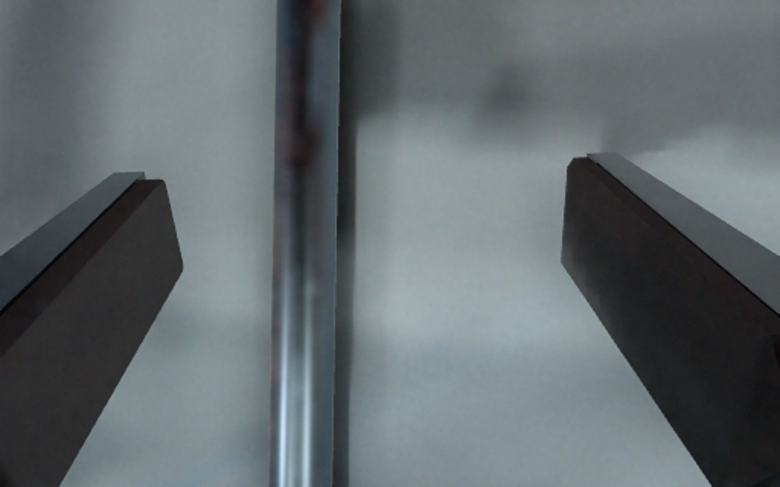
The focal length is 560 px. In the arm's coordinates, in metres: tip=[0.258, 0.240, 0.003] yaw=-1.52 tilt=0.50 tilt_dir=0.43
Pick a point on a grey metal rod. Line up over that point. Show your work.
Grey metal rod: pixel (313, 58)
Where the gripper would land: (403, 222)
Error right in the picture: about -0.013 m
Error up in the picture: about 0.031 m
Picture right, in the arm's axes = (cos(yaw), sin(yaw)) = (cos(-1.52), sin(-1.52)) = (0.051, -0.999)
Picture up, in the arm's axes = (-sin(yaw), cos(yaw)) = (0.999, 0.051)
Move = error right * picture right + error up * picture up = -0.013 * (0.051, -0.999) + 0.031 * (0.999, 0.051) = (0.030, 0.015) m
Goal = tip + move = (0.258, 0.240) + (0.030, 0.015) = (0.288, 0.255) m
Length of the move = sqrt(0.030^2 + 0.015^2) = 0.034 m
Already lined up (within 0.02 m)? 0.034 >= 0.02, so no
